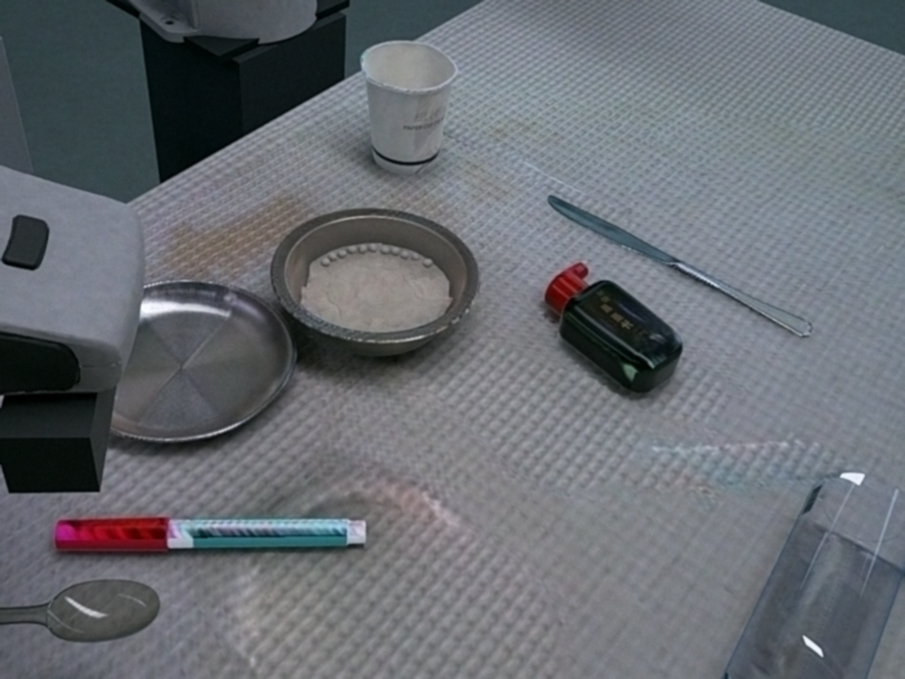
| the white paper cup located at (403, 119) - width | 6 centimeters |
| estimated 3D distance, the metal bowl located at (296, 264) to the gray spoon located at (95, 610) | 30 centimeters |
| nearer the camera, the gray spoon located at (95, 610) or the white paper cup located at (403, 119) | the gray spoon |
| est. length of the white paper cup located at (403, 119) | 10 centimeters |
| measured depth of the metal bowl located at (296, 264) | 66 centimeters |
